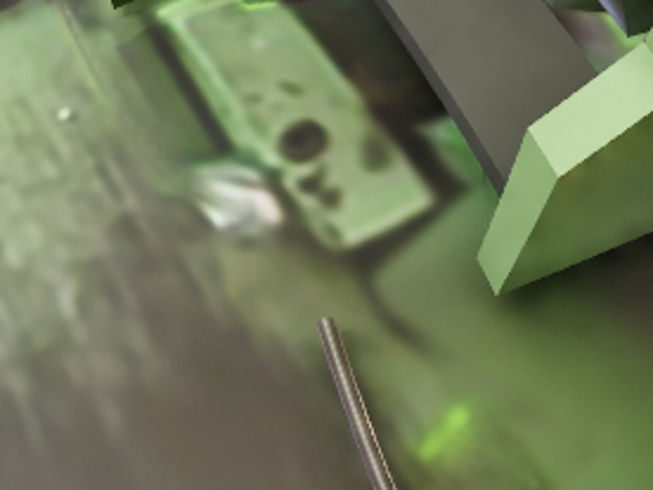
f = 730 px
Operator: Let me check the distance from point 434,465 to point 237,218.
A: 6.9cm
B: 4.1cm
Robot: A
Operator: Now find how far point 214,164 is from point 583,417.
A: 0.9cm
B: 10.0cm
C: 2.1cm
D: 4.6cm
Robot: B
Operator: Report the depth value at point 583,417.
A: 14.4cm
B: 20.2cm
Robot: A
